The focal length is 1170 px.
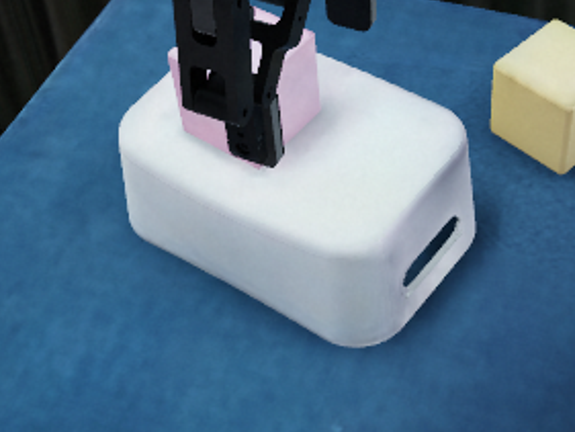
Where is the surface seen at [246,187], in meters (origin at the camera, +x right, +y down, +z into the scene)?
(-0.027, -0.019, 0.770)

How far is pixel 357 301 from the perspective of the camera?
764 millimetres

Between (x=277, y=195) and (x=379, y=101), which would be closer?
(x=277, y=195)

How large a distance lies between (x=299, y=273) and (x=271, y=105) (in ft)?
1.048

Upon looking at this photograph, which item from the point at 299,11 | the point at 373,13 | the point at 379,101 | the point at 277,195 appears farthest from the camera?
the point at 379,101

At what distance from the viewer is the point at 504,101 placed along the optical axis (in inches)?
34.44

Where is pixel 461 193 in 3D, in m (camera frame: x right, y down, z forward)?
(0.118, -0.015, 0.802)

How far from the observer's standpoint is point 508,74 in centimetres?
85.3

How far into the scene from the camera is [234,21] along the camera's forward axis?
400mm

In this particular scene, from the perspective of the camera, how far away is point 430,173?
76.6cm

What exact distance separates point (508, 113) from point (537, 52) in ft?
0.164

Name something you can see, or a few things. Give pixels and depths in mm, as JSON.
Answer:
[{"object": "yellow cube", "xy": [557, 78], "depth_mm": 843}, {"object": "white box", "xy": [348, 193], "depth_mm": 759}]

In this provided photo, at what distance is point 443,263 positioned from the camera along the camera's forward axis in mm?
817

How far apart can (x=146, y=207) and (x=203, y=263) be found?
0.187 feet

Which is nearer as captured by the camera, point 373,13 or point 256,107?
point 256,107

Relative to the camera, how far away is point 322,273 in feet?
2.460

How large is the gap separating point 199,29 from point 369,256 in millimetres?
353

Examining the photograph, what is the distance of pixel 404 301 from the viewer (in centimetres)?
78.9
